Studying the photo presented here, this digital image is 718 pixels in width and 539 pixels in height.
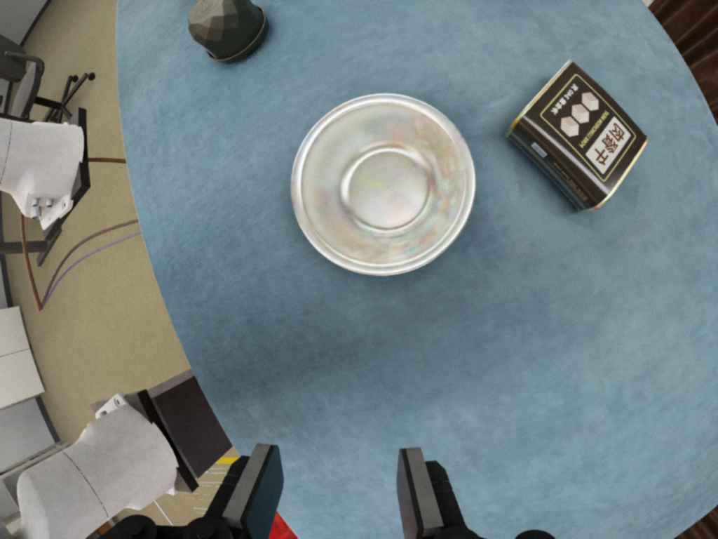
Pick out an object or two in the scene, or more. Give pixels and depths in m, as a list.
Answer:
- dark rectangular container [569, 132]: 0.179 m
- silver metal bowl [373, 194]: 0.262 m
- black dome container [217, 33]: 0.228 m

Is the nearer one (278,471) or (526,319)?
(278,471)

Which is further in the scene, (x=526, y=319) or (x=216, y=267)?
(x=216, y=267)

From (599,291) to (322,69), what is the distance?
0.332 m

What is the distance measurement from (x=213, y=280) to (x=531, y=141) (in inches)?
12.68

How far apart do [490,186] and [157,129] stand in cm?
39.1

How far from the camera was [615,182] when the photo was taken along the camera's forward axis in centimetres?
17.3

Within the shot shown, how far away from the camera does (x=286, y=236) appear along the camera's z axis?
0.938 feet

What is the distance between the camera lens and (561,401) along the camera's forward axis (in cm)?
23.8

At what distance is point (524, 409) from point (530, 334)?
7.5cm

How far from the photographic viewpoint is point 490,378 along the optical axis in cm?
25.3

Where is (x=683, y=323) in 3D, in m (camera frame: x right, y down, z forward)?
(0.336, 0.055, 0.198)

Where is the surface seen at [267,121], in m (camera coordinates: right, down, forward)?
(-0.091, -0.148, 0.282)

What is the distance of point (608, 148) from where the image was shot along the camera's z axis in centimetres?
17.2

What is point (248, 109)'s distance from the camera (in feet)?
0.938

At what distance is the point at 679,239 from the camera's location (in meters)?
0.195

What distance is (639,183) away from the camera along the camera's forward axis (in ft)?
0.670
